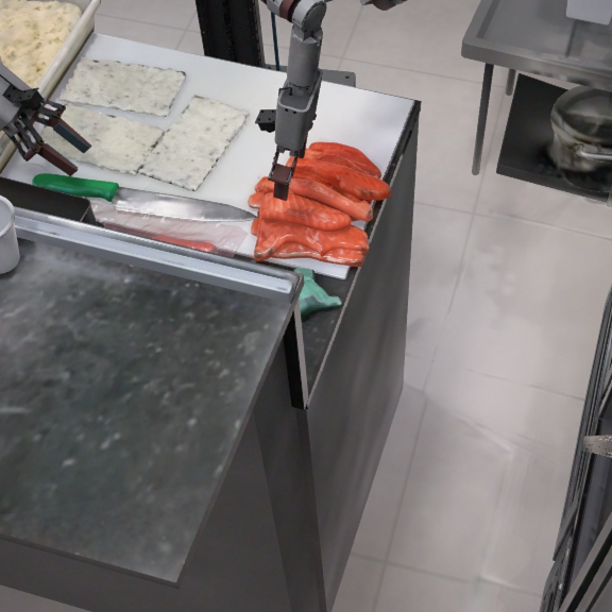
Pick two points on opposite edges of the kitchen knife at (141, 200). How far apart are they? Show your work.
Physical size: about 34.5 cm
Edge pixels: (31, 179), (243, 220)
Size in pixels = sqrt((243 - 31)^2 + (220 - 179)^2) = 216 px
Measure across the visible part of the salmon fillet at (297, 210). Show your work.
Physical size: about 14.2 cm
Edge pixels: (261, 203), (351, 221)
Size in pixels = sqrt((351 - 261)^2 + (221 - 203)^2) = 92 px
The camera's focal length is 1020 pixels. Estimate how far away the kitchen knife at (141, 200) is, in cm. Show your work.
Distance from the camera = focal length * physical size / size in pixels = 1020 * 34.5 / 216 = 162.9 cm
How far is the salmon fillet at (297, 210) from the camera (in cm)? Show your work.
Distance from the camera = focal length * physical size / size in pixels = 1020 * 14.2 / 92 = 157.4 cm
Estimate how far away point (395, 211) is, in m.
1.792
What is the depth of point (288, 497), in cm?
155.3
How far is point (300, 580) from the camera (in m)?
1.846
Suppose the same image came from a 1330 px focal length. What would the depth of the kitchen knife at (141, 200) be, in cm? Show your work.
Distance from the camera = focal length * physical size / size in pixels = 1330 * 34.5 / 216 = 212.4 cm
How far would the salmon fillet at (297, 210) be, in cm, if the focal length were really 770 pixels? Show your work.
Distance from the camera = focal length * physical size / size in pixels = 770 * 14.2 / 92 = 118.8 cm
